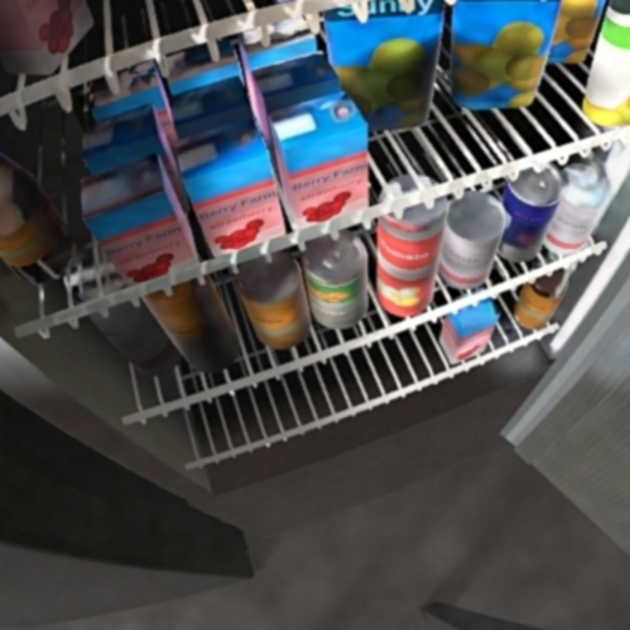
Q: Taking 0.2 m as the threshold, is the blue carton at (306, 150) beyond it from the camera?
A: Yes.
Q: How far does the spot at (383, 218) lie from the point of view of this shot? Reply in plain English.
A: The scene depth at the spot at (383, 218) is 0.387 m.
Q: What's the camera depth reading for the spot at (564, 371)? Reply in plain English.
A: From the lens, the spot at (564, 371) is about 0.744 m away.
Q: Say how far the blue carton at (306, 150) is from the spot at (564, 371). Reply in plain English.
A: The direct distance between the blue carton at (306, 150) and the spot at (564, 371) works out to 0.619 m.
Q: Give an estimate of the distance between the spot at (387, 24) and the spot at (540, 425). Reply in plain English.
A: The estimated distance from the spot at (540, 425) to the spot at (387, 24) is 0.787 m.
